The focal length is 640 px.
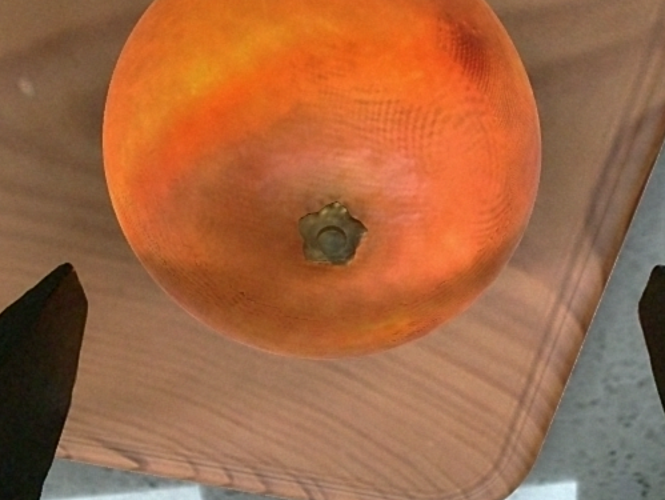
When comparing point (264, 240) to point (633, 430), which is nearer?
point (264, 240)

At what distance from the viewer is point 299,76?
0.08 meters

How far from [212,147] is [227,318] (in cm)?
2.7

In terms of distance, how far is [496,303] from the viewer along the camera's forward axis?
17.0cm

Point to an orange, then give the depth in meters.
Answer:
(249, 107), 0.079 meters

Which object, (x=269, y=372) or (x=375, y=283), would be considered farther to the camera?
(x=269, y=372)

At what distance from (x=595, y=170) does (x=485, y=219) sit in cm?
8.2

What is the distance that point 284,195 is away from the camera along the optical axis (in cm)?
8.2

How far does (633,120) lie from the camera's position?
0.15m

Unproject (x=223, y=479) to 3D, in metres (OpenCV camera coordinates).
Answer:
(-0.032, 0.067, 0.193)

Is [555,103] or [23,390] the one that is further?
[555,103]

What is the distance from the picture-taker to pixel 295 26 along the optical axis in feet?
0.26

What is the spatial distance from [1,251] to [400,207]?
127mm

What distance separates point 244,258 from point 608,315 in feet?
0.46

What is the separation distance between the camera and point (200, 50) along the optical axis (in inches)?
3.21

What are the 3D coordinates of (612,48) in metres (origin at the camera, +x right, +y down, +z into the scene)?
(0.065, -0.047, 0.146)

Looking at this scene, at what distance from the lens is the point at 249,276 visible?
8.8 cm

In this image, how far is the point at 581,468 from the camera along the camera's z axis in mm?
210
